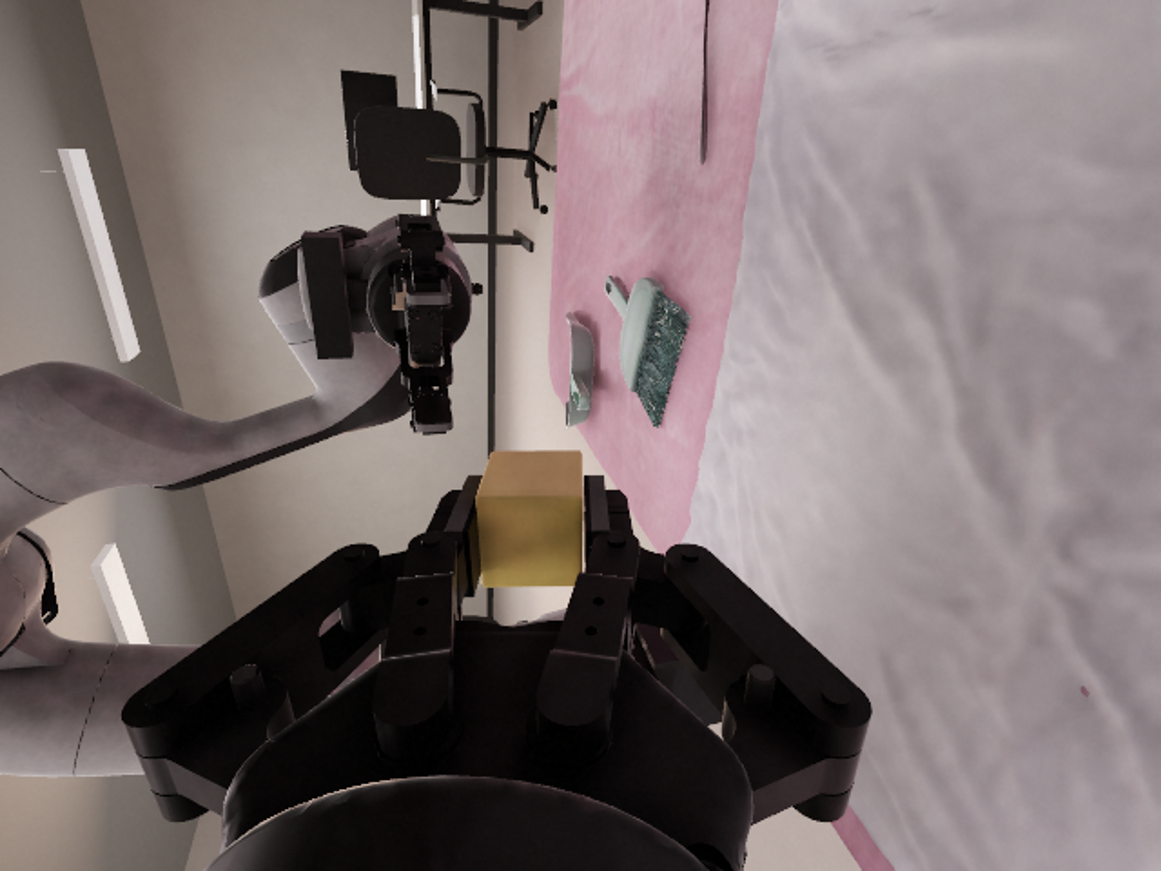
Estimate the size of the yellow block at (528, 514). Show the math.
Actual size ~ 4.4 cm
Endpoints: (528, 450), (528, 586)
Size in pixels = 586 - 450 = 136 px
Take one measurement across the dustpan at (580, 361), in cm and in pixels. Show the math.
Actual size ~ 12.7 cm
Endpoints: (580, 325), (580, 422)
Size in pixels = 422 - 325 = 97 px
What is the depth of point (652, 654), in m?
0.635
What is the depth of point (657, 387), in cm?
55.1
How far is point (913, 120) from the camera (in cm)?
27.0
